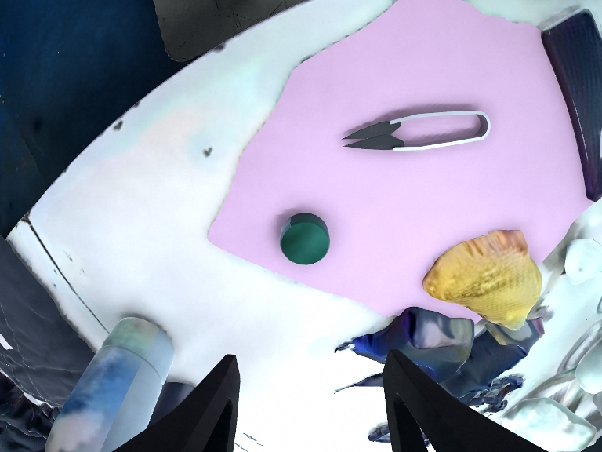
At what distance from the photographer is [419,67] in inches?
6.41

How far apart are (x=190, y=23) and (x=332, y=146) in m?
0.647

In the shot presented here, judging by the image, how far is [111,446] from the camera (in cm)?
13.2

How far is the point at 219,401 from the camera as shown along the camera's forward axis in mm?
68

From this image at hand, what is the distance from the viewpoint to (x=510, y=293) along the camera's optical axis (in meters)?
0.201

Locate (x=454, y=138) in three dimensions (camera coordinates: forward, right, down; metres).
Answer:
(0.180, 0.106, -0.060)

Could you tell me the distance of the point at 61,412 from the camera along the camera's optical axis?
0.443 ft

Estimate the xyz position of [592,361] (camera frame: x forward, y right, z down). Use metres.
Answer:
(0.270, 0.464, 0.215)

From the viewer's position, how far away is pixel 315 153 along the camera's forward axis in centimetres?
18.7

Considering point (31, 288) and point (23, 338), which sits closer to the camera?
point (31, 288)

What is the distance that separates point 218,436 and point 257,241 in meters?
0.149

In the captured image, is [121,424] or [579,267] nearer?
[121,424]

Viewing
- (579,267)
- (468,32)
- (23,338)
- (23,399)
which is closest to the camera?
(468,32)

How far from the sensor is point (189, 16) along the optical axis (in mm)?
558

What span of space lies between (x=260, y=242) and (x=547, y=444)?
1.560 feet

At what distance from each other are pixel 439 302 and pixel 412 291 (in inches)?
1.27

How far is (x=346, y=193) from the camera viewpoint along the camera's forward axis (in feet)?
0.647
